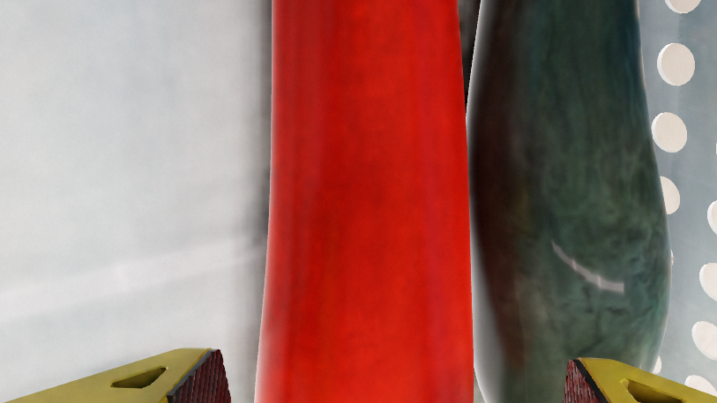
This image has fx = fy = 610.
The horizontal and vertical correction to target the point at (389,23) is 2 mm left and 48 mm up.
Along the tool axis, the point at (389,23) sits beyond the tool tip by 24 mm.
